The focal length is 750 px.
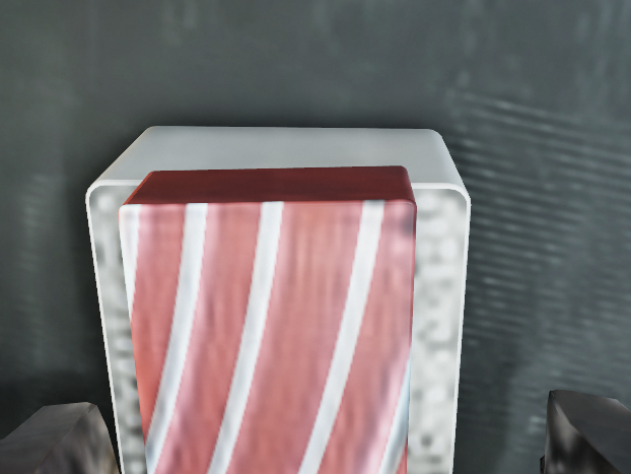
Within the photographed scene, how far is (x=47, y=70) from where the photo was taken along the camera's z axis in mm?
89

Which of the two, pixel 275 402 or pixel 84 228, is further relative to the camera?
pixel 84 228

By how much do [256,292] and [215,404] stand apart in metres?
0.01

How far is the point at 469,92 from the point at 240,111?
0.03m

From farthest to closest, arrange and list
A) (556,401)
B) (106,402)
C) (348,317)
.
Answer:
(106,402)
(556,401)
(348,317)

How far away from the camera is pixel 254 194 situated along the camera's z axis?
0.204 ft

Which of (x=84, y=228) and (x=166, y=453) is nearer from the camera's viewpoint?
(x=166, y=453)

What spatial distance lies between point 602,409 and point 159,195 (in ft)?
0.18

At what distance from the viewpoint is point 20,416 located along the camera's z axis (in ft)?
0.36

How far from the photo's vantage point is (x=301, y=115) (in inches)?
3.54

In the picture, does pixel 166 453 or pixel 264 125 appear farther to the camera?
pixel 264 125

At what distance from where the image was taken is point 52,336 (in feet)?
0.34

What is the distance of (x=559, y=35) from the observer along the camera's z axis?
8.5 cm

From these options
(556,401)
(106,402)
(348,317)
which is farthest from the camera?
(106,402)

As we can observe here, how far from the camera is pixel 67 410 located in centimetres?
8.6

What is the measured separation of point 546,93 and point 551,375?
0.130ft

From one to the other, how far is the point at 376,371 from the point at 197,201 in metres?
0.02

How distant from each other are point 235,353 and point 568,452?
4.0 centimetres

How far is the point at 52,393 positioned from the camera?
0.350 feet

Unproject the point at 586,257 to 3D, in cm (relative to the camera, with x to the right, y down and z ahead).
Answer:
(3.5, 0.3, 9.6)

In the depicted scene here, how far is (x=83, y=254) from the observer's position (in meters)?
0.10

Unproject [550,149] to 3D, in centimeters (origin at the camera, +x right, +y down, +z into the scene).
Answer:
(2.9, -1.1, 9.0)

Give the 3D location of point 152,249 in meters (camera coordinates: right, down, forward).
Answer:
(-0.013, 0.001, 0.062)
